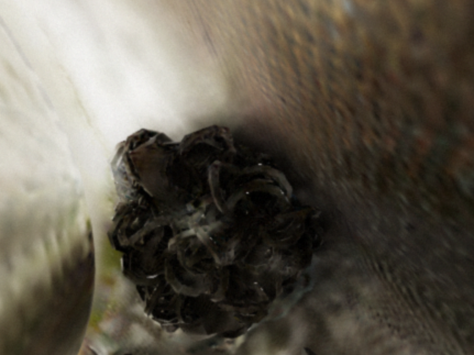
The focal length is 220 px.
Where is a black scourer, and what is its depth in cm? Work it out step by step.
Location: (178, 252)
Edge pixels: (123, 140), (270, 304)
Apparent size = sqrt((270 - 123)**2 + (304 - 140)**2) = 220 px
Actual size ~ 10.8 cm
Distance = focal length * actual size / apparent size = 220 * 10.8 / 220 = 10.8 cm
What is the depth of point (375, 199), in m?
0.069
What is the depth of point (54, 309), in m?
0.083
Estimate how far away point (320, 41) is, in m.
0.043
